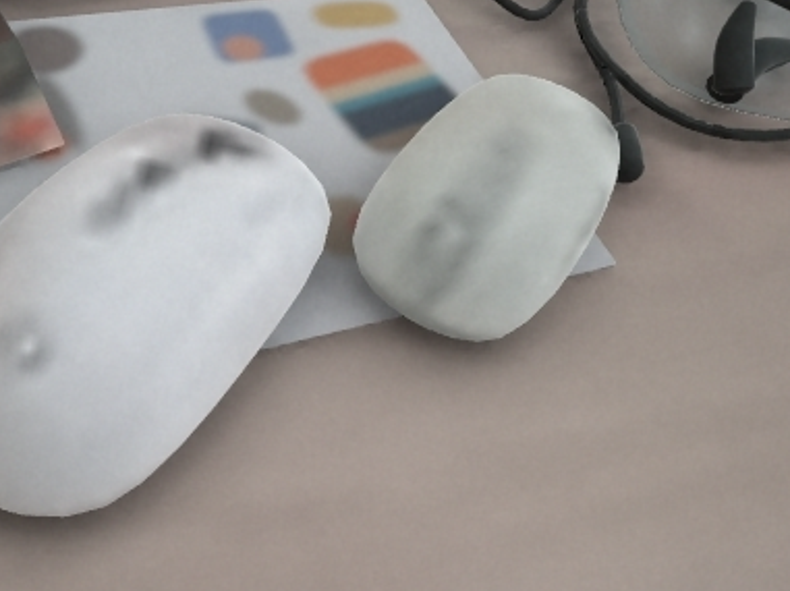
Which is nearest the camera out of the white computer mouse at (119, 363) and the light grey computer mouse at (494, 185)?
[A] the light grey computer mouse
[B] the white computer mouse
B
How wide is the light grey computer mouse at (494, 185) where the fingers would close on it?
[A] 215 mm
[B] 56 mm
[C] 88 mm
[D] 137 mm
B
